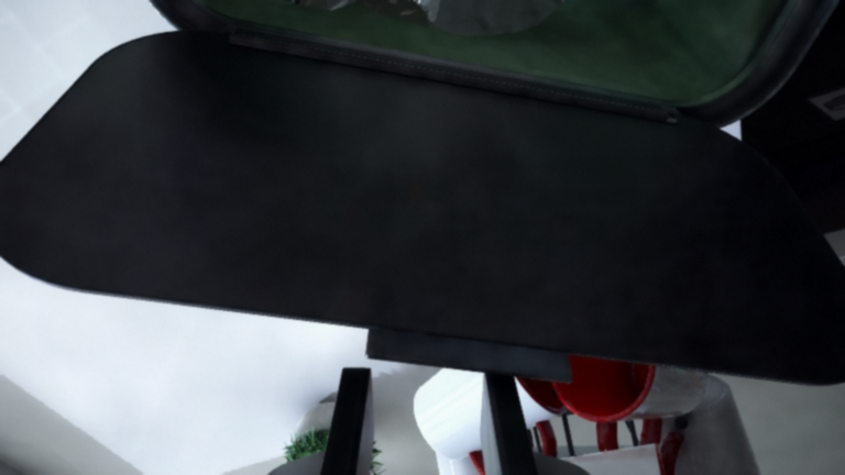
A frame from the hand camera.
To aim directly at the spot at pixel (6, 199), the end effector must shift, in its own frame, up.
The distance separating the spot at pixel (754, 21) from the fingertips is 8 inches.
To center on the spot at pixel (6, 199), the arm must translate left.
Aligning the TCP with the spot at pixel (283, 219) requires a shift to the left.
